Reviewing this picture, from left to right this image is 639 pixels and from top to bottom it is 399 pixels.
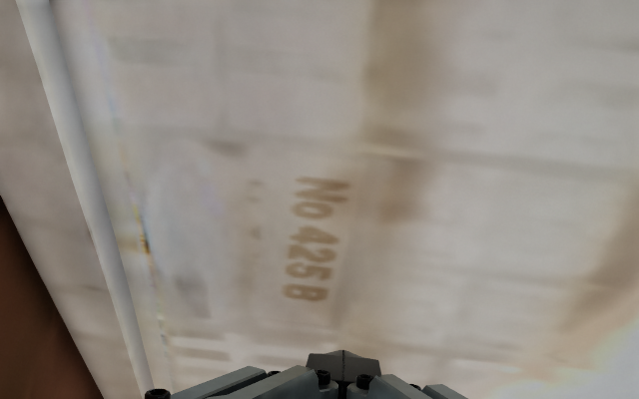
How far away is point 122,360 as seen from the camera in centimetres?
23.5

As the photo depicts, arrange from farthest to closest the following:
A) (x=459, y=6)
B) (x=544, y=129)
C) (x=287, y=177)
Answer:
(x=287, y=177)
(x=544, y=129)
(x=459, y=6)

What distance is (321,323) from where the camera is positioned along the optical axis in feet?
0.747

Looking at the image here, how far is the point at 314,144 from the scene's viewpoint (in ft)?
0.535

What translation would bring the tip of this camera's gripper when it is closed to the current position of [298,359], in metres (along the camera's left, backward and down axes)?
(0.019, -0.022, 0.008)

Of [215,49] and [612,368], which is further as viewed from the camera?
[612,368]

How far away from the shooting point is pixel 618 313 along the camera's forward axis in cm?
20.1

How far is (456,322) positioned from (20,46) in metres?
0.176

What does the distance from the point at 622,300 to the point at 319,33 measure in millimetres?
145

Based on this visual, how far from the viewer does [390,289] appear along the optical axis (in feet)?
0.683

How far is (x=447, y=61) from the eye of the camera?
139 millimetres

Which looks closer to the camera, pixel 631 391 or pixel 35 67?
pixel 35 67

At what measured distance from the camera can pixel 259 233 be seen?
0.193 metres

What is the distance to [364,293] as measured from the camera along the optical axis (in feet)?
0.694

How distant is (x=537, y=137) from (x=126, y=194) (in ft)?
0.428

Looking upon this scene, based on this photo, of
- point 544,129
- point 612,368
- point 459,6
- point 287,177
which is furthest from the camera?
point 612,368

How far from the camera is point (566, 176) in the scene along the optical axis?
16.0 cm

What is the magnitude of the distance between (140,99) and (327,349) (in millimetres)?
137

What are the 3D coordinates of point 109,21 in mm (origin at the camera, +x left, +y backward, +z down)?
(55, -142, -47)

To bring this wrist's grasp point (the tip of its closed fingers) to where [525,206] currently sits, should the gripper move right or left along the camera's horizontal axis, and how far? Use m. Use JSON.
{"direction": "right", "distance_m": 0.055}

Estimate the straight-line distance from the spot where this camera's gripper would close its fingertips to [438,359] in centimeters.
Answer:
4.3

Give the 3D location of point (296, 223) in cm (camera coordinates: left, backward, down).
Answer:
(0.8, -18.8, 0.8)

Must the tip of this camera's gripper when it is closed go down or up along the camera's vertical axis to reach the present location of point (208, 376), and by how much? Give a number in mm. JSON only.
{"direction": "down", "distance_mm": 21}

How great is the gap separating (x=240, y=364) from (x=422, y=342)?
86 millimetres

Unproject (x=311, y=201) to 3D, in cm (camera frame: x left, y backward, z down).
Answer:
(0.3, -18.0, 0.1)

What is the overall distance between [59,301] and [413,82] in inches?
6.13

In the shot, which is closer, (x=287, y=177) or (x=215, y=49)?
(x=215, y=49)
